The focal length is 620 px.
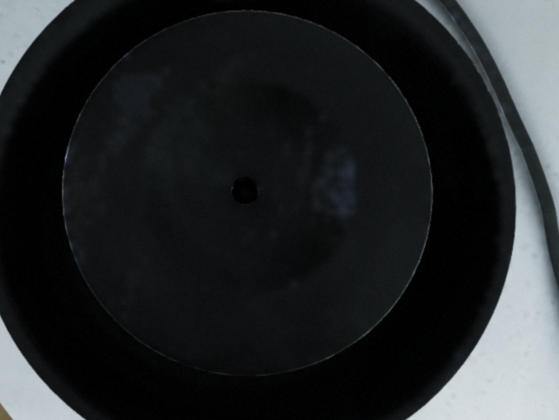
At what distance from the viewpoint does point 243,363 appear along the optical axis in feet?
0.462

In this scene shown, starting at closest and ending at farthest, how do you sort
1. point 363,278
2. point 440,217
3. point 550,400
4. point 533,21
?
point 363,278 < point 440,217 < point 550,400 < point 533,21

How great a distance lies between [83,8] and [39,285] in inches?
2.89

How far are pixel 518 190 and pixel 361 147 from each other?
0.222 meters

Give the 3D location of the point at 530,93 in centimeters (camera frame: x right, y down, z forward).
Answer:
(13.4, -6.3, 35.1)

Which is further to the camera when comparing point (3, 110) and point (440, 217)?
point (440, 217)

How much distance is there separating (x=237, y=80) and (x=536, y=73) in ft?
0.840

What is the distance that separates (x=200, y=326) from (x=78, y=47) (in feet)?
0.260

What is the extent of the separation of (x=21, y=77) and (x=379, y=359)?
11.8 cm

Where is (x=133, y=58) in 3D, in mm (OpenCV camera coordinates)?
(-36, -37, 148)

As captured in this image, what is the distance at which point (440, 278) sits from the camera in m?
0.173

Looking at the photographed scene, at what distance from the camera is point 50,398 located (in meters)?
0.305

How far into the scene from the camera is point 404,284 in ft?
0.483

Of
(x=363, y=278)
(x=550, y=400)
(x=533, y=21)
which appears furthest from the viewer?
(x=533, y=21)

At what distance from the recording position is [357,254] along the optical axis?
0.475ft

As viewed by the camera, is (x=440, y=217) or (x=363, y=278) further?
(x=440, y=217)

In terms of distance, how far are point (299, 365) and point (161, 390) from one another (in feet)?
0.144

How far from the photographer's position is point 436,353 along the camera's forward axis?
6.19 inches

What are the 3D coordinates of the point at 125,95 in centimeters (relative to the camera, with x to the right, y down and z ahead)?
(-3.7, -2.7, 14.5)

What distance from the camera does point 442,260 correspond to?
175 millimetres

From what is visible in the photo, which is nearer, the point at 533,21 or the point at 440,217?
the point at 440,217

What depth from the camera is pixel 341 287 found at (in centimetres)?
14.4

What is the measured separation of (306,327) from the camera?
0.466 feet
